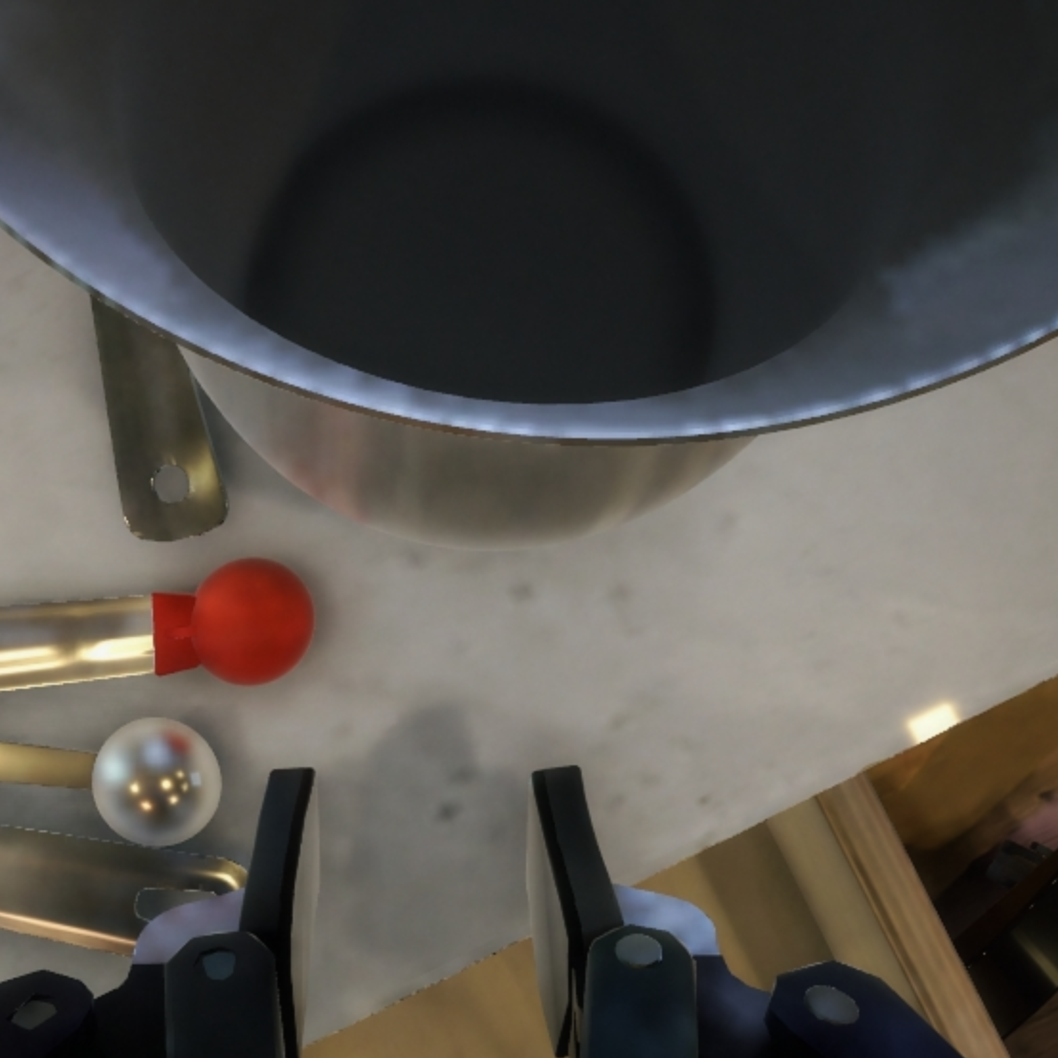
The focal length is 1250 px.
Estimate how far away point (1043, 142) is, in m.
0.08
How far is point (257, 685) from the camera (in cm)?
21.4
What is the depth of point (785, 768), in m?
0.21
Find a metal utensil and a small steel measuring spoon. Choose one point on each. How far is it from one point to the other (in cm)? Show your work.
Metal utensil: at (148, 418), depth ≈ 21.1 cm
Small steel measuring spoon: at (157, 802), depth ≈ 20.3 cm
Gap in the image plane ≈ 6.3 cm
Depth gap = 21.1 − 20.3 = 0.8 cm
Distance = √(gap in the image plane² + depth gap²) = √(6.3² + 0.8²) = 6.4 cm
